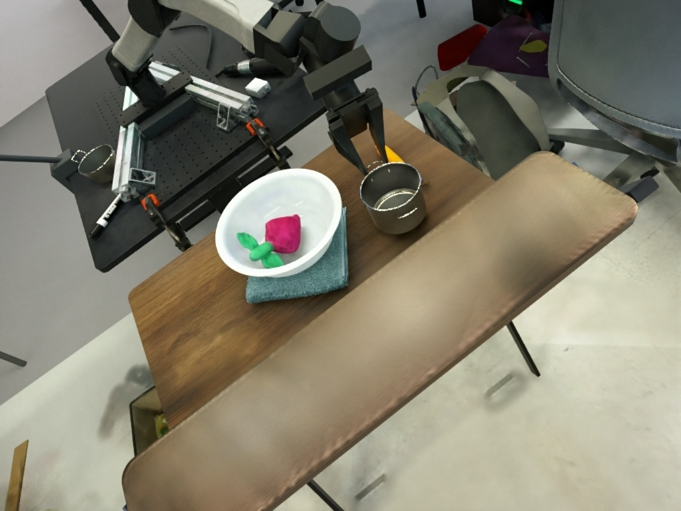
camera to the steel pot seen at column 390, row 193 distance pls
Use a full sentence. In camera coordinates, the steel pot seen at column 390, row 193 has a depth of 74.2 cm.
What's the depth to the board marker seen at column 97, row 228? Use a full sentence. The board marker seen at column 97, row 228 has a depth from the camera of 92.1 cm.
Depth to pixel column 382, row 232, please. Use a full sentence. Relative to the camera, pixel column 382, row 232 sits at a depth of 72.3 cm.
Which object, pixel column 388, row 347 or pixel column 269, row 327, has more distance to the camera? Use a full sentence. Of the pair pixel column 388, row 347 and pixel column 269, row 327, the one farther out is pixel column 269, row 327.
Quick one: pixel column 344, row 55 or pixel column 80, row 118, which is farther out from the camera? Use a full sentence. Between pixel column 80, row 118 and pixel column 344, row 55, the one lying at greater depth is pixel column 80, row 118.
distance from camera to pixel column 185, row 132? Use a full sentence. The depth of pixel column 185, row 132 is 101.3 cm.
